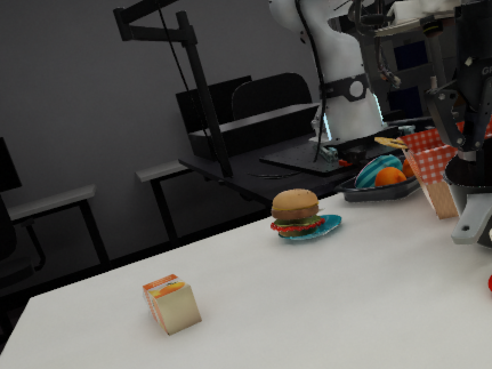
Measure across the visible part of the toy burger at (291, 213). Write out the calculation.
Physical size ~ 6.6 cm
Edge pixels: (271, 213), (317, 213)
Size in the image = 317 - 271 = 46 px
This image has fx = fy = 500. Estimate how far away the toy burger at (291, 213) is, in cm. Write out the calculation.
Distance = focal length * physical size / size in the image = 500 * 6.6 / 46 = 71.7 cm
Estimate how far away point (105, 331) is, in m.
0.574
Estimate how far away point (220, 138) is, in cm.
131.9
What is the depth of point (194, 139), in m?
1.891
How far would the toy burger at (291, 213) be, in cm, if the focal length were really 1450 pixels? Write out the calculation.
Distance = focal length * physical size / size in the image = 1450 * 6.6 / 46 = 208.0 cm
